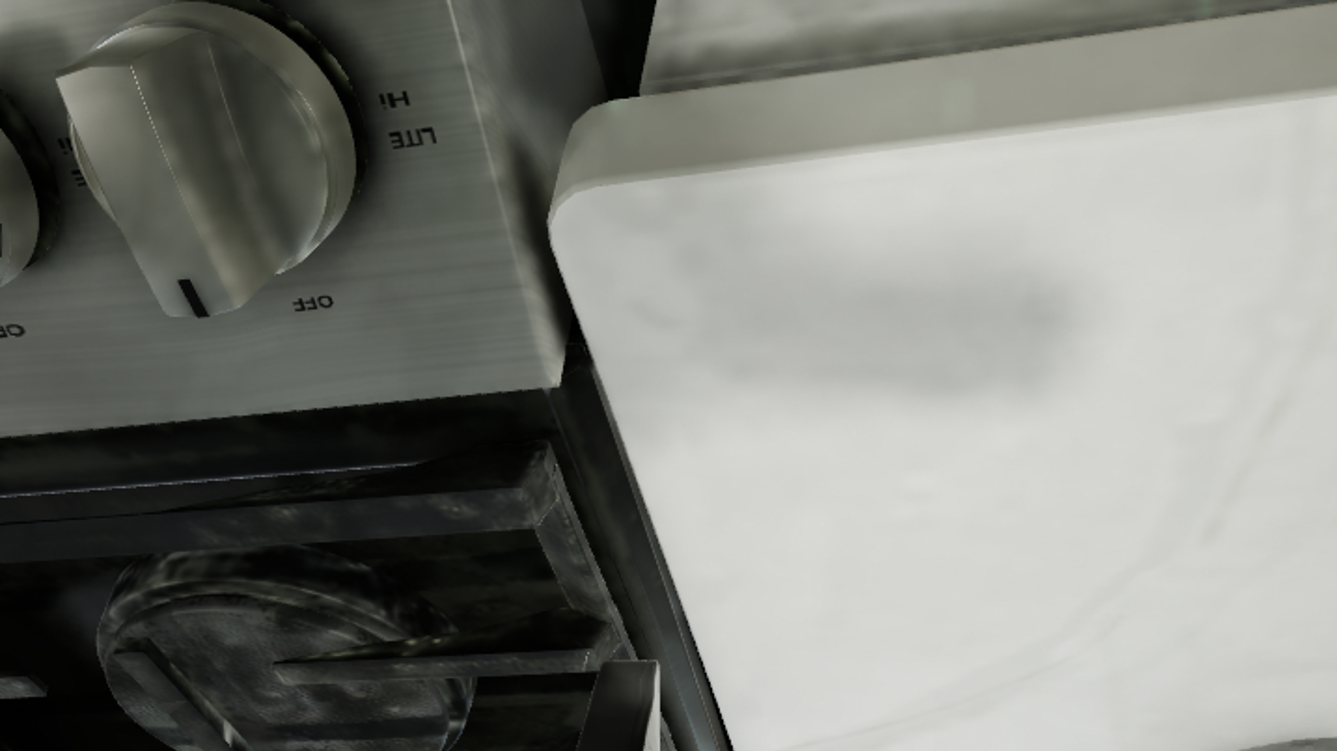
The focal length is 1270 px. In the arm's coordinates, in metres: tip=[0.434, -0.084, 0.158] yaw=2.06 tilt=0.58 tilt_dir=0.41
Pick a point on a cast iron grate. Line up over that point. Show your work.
Cast iron grate: pixel (519, 476)
Going straight down, the gripper lands at: (938, 179)
Gap right in the image ~ -0.086 m
Gap up in the image ~ -0.066 m
Image right, in the arm's axes = (cos(yaw), sin(yaw)) = (cos(2.06), sin(2.06)) = (-0.470, 0.883)
Image up, in the arm's axes = (-sin(yaw), cos(yaw)) = (-0.883, -0.470)
Move = gap right * image right + gap up * image up = -0.086 * (-0.470, 0.883) + (-0.066) * (-0.883, -0.470) = (0.099, -0.045) m
Goal = tip + move = (0.434, -0.084) + (0.099, -0.045) = (0.533, -0.129) m
Length of the move = sqrt(0.099**2 + (-0.045)**2) = 0.109 m
Lined up before the move (within 0.02 m)? 0.109 >= 0.02, so no
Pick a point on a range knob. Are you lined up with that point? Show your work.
Range knob: pixel (153, 138)
Going straight down, the gripper lands at: (938, 179)
Gap right in the image ~ -0.138 m
Gap up in the image ~ 0.022 m
Image right, in the arm's axes = (cos(yaw), sin(yaw)) = (cos(2.06), sin(2.06)) = (-0.470, 0.883)
Image up, in the arm's axes = (-sin(yaw), cos(yaw)) = (-0.883, -0.470)
Move = gap right * image right + gap up * image up = -0.138 * (-0.470, 0.883) + 0.022 * (-0.883, -0.470) = (0.045, -0.132) m
Goal = tip + move = (0.434, -0.084) + (0.045, -0.132) = (0.479, -0.216) m
Length of the move = sqrt(0.045**2 + (-0.132)**2) = 0.139 m
Lined up (within 0.02 m)? 0.139 >= 0.02, so no
